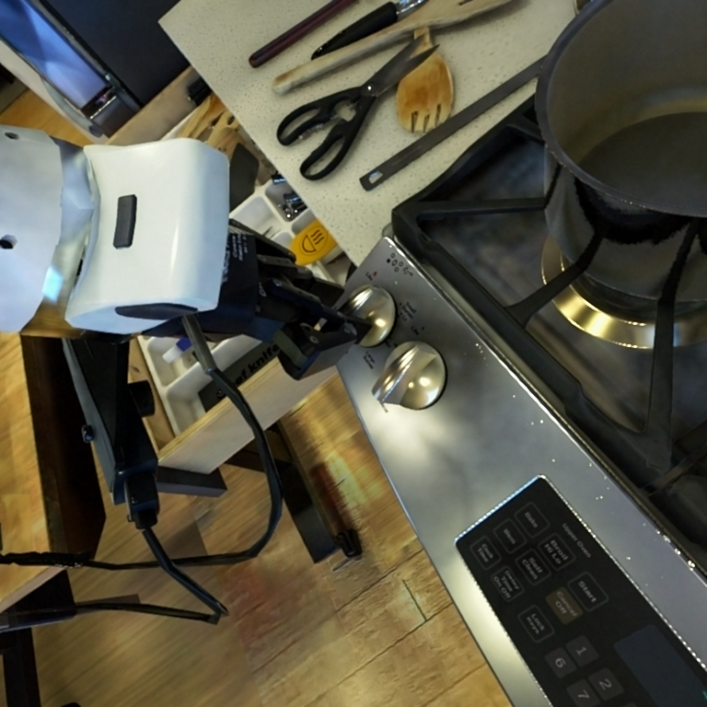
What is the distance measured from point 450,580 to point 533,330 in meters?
0.201

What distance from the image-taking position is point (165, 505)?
59.65 inches

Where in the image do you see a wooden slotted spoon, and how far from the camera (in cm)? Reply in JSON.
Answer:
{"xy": [433, 74], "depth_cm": 47.3}

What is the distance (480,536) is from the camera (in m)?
0.317

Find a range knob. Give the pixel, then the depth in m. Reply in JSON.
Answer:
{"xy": [418, 383], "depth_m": 0.340}

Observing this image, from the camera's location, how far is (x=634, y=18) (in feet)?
0.873

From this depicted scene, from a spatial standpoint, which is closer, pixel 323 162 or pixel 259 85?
pixel 323 162

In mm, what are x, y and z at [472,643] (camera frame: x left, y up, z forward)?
(-281, -683, 1068)

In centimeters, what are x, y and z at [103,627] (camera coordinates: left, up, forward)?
(79.7, -87.3, 144.3)

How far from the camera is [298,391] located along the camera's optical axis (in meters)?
0.581

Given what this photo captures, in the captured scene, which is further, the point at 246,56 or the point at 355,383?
the point at 246,56

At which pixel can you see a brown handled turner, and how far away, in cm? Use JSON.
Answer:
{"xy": [303, 30], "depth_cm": 58.2}

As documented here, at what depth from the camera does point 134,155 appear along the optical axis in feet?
0.582

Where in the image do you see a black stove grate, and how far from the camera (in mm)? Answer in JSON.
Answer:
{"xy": [625, 448], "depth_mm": 268}

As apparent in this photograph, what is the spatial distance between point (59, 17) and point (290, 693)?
1516 millimetres

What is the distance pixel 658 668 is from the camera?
0.815ft

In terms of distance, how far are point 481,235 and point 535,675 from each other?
0.332 m

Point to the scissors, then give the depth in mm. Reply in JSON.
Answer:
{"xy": [362, 96], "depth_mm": 494}

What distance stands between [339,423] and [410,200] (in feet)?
3.489

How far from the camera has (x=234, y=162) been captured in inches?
28.20

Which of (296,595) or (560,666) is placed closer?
(560,666)

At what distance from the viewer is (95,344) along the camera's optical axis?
24.7cm

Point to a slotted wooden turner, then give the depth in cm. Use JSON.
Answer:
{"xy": [303, 75], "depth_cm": 54.5}
